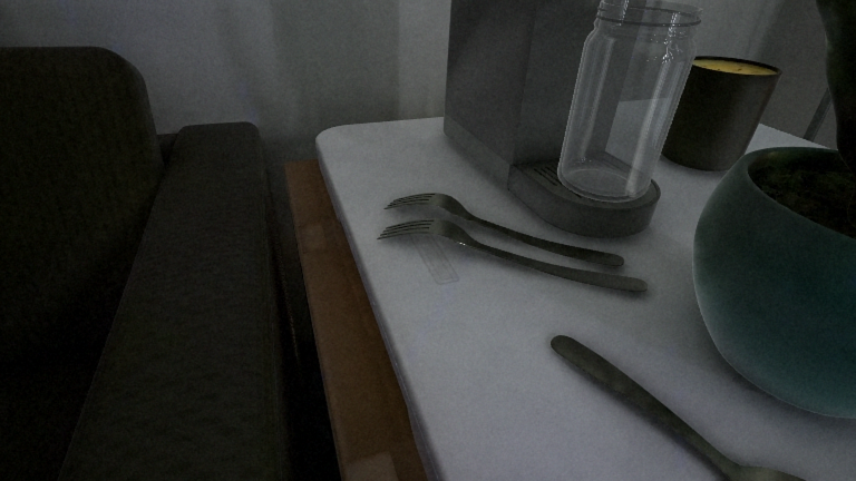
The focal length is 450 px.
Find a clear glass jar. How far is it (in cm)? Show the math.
Pixel: (629, 61)
Edges: (575, 87), (676, 109)
Span in the image = sqrt((676 - 575)^2 + (109 - 87)^2) = 103 px
True span ≈ 7.2 cm
Depth = focal length * true span / span in the image = 450 * 7.2 / 103 = 31.5 cm
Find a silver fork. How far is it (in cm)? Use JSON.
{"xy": [446, 199], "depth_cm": 37.5}
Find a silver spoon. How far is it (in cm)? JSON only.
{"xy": [628, 386], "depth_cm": 23.4}
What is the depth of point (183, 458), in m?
0.251
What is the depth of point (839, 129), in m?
0.198
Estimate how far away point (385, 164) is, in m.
0.478
